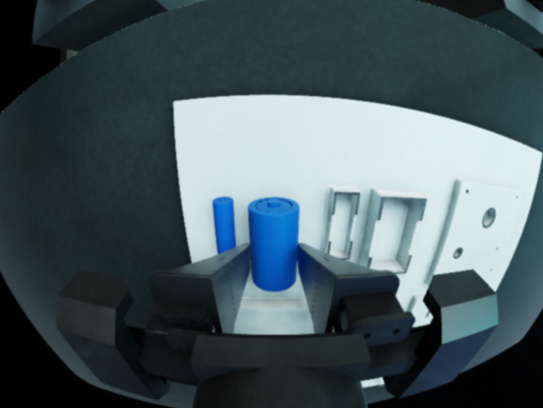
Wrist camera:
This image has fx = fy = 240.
farther item, pixel (156,388) vs the thin blue cylinder at (220,217): The thin blue cylinder at (220,217)
camera depth of the large blue cylinder at (274,232): 14.0 centimetres
pixel (328,274) camera depth: 8.9 centimetres
pixel (94,25) depth (from camera): 15.4 centimetres
